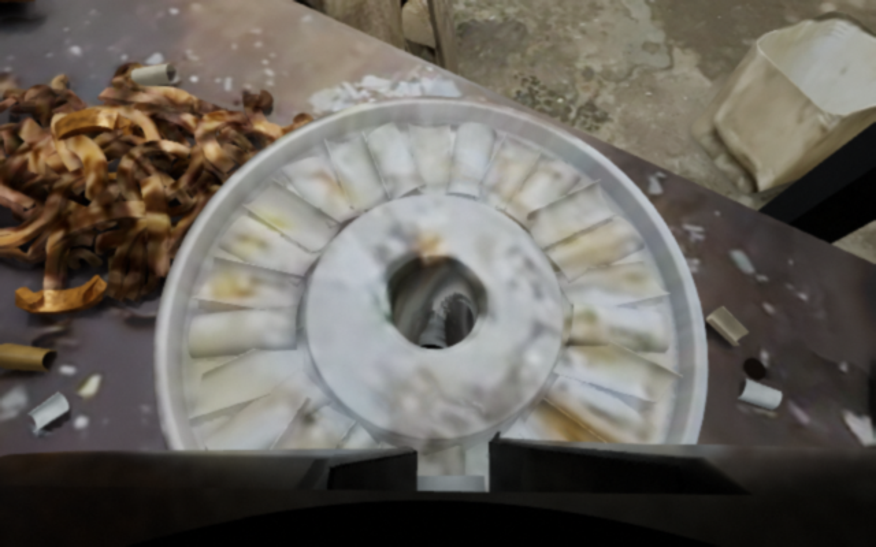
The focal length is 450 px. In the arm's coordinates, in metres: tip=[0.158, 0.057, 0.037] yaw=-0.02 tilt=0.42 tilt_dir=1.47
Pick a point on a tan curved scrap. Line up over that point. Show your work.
Tan curved scrap: at (22, 353)
Spot straight below the gripper: (450, 473)
Offset right in the image ~ -0.166 m
Offset up in the image ~ 0.043 m
Image right, in the arm's axes = (cos(yaw), sin(yaw)) = (cos(-0.02), sin(-0.02)) = (1.000, -0.020)
Image up, in the arm's axes = (-sin(yaw), cos(yaw)) = (0.020, 1.000)
Move = offset right * image right + offset up * image up = -0.166 * (1.000, -0.020) + 0.043 * (0.020, 1.000) = (-0.165, 0.046) m
Target = tip + move = (0.158, 0.057) + (-0.165, 0.046) = (-0.007, 0.103) m
Length of the move = sqrt((-0.165)**2 + 0.046**2) = 0.171 m
Lined up before the move (within 0.02 m)? 0.171 >= 0.02, so no
